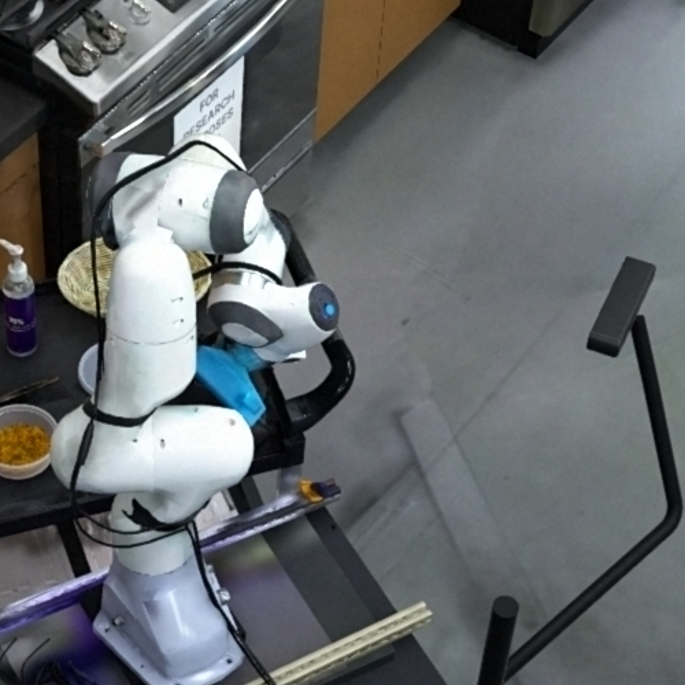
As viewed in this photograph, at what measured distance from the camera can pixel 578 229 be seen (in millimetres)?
4744

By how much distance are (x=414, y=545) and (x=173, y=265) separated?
1.649 meters

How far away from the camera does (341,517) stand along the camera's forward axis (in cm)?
418.9

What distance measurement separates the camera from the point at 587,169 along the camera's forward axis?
15.983 feet

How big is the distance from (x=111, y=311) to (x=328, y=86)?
208.8 cm

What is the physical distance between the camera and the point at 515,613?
2.613 meters

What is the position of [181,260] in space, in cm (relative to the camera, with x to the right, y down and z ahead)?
(-19.3, -9.8, 262.5)

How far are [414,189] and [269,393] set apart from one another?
168.4 centimetres

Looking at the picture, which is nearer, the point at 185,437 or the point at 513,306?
the point at 185,437

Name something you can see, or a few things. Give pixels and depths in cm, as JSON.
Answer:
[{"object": "purple pump bottle", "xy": [18, 337], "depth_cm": 328.8}, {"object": "clear plastic bowl", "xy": [43, 419], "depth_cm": 320.8}]

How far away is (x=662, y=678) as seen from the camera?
3988mm

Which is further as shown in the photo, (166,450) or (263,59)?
(263,59)

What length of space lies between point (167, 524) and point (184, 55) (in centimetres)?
128.2

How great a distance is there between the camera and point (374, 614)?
311.8 centimetres

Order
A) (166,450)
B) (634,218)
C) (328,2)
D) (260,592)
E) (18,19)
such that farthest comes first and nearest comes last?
(634,218) → (328,2) → (18,19) → (260,592) → (166,450)

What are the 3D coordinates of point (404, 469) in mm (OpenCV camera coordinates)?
(122, 248, 4276)

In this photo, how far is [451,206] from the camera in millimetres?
4767

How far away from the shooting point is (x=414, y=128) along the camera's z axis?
16.159 ft
